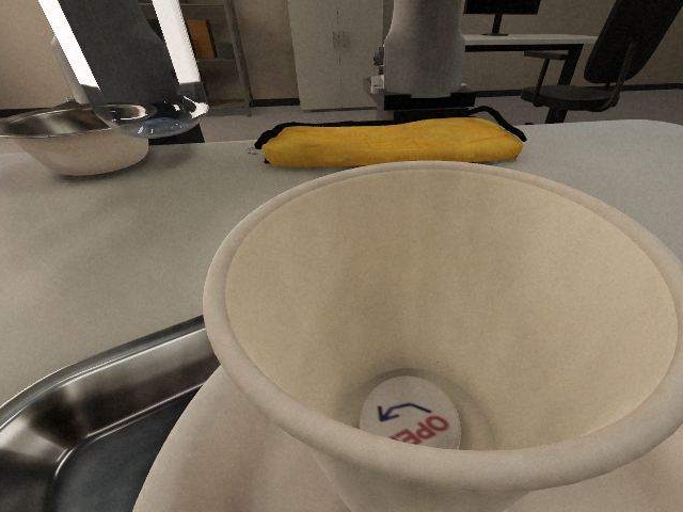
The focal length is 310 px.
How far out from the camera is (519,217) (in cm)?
7.3

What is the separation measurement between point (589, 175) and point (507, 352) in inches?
12.36

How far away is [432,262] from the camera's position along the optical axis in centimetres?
9.5

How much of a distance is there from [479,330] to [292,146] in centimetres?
28.3

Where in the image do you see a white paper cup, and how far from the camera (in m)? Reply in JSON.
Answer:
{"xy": [365, 262], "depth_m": 0.094}

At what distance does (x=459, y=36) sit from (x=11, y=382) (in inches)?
26.04

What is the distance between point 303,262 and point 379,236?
0.080ft

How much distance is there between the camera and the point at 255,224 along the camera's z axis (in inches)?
2.56

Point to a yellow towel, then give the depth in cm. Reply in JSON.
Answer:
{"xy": [365, 147], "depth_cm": 33.4}

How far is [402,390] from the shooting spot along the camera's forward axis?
0.104m

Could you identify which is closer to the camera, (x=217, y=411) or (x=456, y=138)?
(x=217, y=411)

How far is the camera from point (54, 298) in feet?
0.636

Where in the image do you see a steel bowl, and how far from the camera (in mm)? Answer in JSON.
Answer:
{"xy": [80, 129], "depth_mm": 384}

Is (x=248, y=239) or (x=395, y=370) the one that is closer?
(x=248, y=239)

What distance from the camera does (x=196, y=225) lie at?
9.92 inches

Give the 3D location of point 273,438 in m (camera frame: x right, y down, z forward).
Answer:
(-0.024, 0.067, 0.116)

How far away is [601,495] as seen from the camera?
0.089m

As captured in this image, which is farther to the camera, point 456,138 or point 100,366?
point 456,138

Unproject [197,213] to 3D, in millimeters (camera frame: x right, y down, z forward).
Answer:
(-116, -34, 267)

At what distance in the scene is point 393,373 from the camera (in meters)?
0.121
